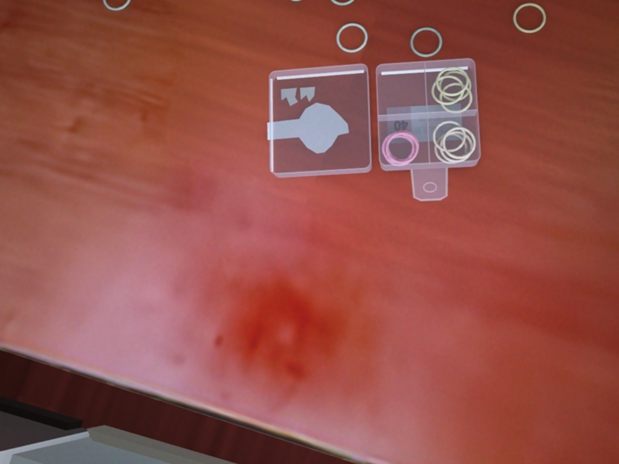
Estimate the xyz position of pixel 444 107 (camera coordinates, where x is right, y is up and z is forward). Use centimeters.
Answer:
(8.5, 7.9, 46.4)

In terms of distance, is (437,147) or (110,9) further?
(110,9)

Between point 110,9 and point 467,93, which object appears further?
point 110,9

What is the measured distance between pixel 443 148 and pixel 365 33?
9.6 centimetres

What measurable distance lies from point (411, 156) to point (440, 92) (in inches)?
1.87

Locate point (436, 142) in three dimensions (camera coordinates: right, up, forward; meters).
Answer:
(0.079, 0.055, 0.457)

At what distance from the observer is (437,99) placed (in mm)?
463

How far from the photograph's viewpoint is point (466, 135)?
45.7cm

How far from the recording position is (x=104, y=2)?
1.678 ft

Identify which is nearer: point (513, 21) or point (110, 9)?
point (513, 21)

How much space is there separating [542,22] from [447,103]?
82 millimetres

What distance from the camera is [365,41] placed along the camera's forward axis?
0.482 m

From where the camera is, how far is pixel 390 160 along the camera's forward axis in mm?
458

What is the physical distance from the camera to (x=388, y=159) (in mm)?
459

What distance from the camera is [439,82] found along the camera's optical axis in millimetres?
470

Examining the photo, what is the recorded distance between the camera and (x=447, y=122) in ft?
1.505

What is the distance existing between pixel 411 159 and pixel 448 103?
43mm
